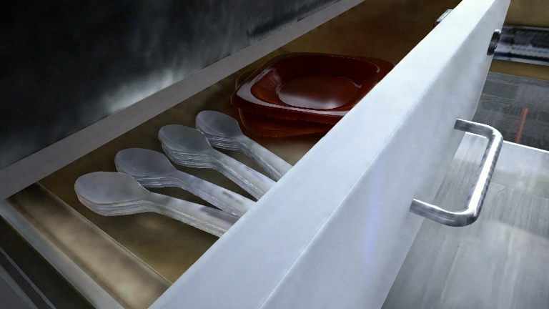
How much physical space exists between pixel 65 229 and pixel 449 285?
3.411 feet

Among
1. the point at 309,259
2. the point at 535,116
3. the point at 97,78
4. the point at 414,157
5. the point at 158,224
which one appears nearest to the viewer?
the point at 309,259

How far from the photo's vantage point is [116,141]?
0.315m

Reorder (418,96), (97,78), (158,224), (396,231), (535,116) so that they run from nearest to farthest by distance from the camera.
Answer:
(97,78) < (418,96) < (396,231) < (158,224) < (535,116)

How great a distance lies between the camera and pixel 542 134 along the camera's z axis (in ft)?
4.751

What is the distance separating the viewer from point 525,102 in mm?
1666

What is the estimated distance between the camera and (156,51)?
0.381ft

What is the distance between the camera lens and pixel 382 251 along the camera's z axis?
0.519 feet

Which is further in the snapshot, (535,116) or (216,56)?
(535,116)

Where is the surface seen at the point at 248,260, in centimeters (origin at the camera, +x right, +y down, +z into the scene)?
(-0.6, 2.3, 7.3)

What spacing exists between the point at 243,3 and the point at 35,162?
0.333 ft

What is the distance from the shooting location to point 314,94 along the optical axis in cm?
34.6

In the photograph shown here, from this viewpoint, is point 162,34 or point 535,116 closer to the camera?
point 162,34

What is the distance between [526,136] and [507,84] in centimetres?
52.7

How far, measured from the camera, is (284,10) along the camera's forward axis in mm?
168

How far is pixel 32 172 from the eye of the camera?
122 mm

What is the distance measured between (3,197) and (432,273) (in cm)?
105.4

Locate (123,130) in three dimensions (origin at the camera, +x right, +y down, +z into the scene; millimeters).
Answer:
(-66, -10, 147)

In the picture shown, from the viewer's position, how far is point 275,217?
0.083 metres

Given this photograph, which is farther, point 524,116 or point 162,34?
point 524,116

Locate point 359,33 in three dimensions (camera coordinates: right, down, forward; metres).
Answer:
(0.100, -0.143, 0.400)

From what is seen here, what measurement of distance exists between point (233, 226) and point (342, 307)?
67 millimetres

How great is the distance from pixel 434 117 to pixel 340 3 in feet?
0.489
